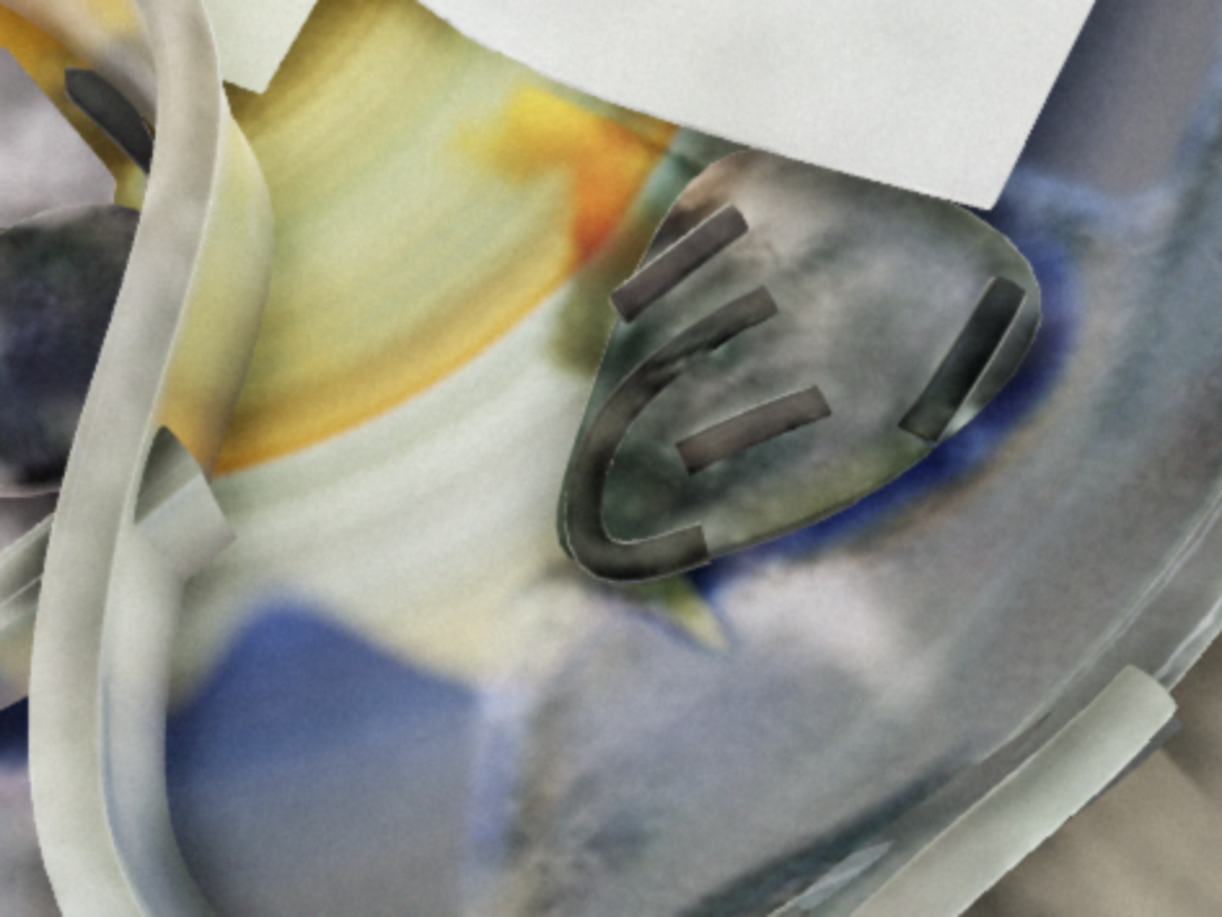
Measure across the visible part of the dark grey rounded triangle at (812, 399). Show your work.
Actual span ≈ 3.5 cm
Endpoints: (606, 344), (949, 436)
Span in pixels = √((949 − 606)² + (436 − 344)²) = 355 px
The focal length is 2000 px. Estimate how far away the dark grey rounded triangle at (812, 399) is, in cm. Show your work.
Depth = focal length × actual span ÷ span in pixels = 2000 × 3.5 ÷ 355 = 19.7 cm
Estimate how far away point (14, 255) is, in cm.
20.0
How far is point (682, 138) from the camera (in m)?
0.212
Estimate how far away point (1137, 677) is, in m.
0.164
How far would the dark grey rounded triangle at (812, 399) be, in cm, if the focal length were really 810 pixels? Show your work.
Depth = focal length × actual span ÷ span in pixels = 810 × 3.5 ÷ 355 = 8.0 cm
